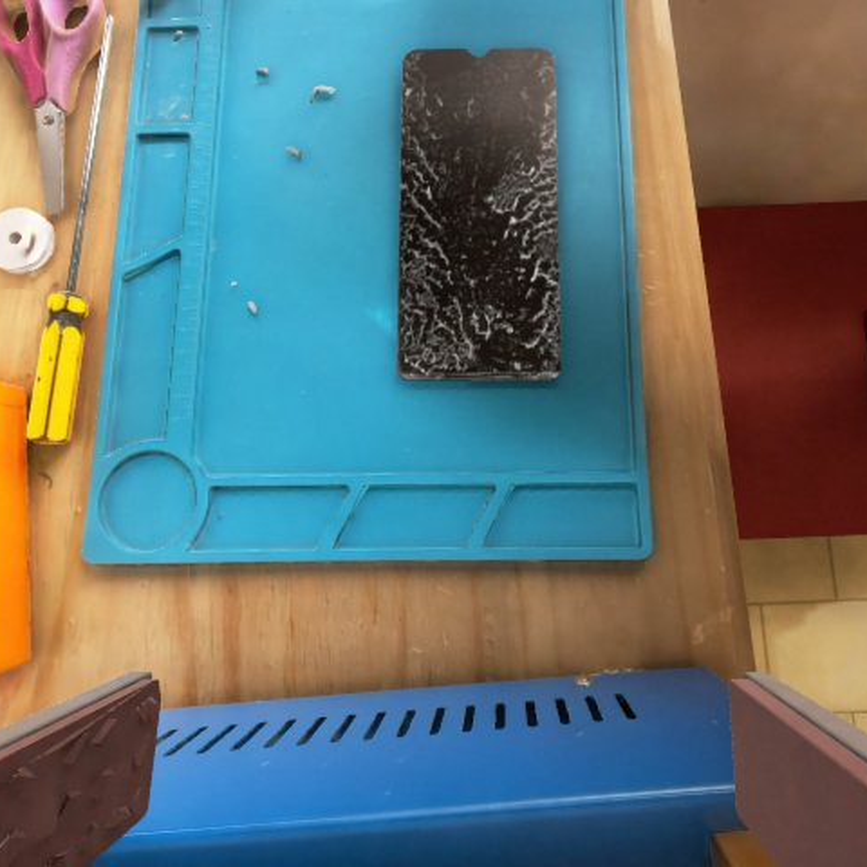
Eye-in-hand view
* **object width the black phone:** 7.3 cm
* **the black phone length:** 15.7 cm
* **camera-to-white disc located at (9, 233) distance:** 22.8 cm
* **depth to the blue silicone mat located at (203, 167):** 23.2 cm
